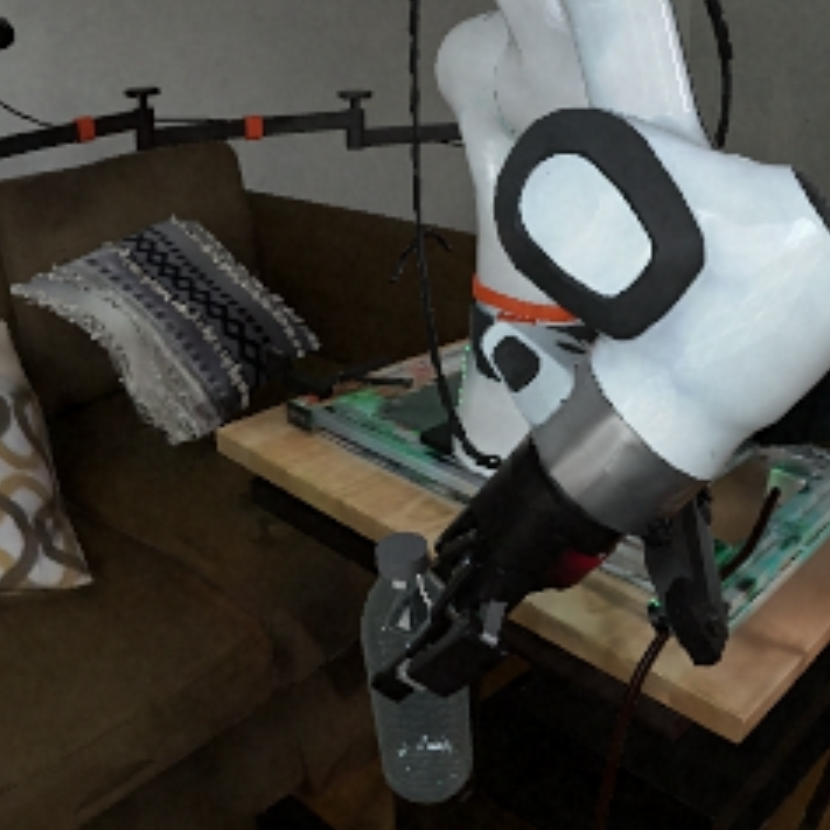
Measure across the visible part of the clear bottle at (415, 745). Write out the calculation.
Physical size ~ 6.0 cm
Endpoints: (378, 747), (472, 743)
Size in the image = sqrt((472 - 378)**2 + (747 - 743)**2) = 94 px
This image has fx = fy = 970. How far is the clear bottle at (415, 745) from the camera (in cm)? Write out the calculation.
Depth = focal length * physical size / size in the image = 970 * 6.0 / 94 = 61.9 cm
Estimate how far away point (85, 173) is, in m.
1.713
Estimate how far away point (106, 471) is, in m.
1.534
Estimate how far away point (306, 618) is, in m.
1.227
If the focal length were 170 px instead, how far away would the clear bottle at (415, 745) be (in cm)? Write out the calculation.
Depth = focal length * physical size / size in the image = 170 * 6.0 / 94 = 10.9 cm
